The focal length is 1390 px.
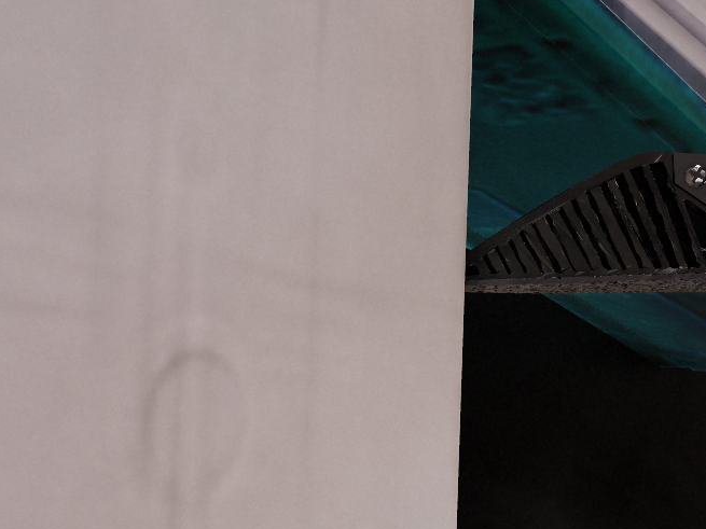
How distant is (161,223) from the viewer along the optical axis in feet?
0.731

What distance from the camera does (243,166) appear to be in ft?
0.783

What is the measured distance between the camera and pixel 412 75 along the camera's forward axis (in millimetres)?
279

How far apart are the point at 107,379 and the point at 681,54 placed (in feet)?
1.505

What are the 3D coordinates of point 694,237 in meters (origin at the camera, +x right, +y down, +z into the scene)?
(0.069, -0.005, 0.288)

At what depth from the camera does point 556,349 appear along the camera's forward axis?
76.8 cm

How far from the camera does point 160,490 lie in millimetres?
220

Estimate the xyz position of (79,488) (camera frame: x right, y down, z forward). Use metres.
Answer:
(-0.041, 0.034, 0.207)

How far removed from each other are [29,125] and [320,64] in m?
0.070

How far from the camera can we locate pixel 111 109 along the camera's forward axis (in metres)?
0.215

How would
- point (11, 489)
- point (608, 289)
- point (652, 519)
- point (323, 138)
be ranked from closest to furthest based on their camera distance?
point (11, 489) < point (323, 138) < point (608, 289) < point (652, 519)

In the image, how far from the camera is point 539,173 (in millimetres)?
581

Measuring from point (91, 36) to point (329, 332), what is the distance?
7.4 cm

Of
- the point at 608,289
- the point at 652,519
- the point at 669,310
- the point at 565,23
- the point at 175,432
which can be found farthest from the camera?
the point at 652,519

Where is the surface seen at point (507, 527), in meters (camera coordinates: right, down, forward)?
(0.079, 0.135, 0.721)

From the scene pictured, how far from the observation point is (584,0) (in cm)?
44.7

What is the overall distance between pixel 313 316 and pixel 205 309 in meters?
0.028

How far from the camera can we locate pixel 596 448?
0.799 meters

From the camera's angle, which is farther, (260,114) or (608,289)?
(608,289)

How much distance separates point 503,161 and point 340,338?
0.327 meters

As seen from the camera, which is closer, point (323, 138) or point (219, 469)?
point (219, 469)

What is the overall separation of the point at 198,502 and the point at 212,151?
0.058 m

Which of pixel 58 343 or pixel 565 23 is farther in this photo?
pixel 565 23
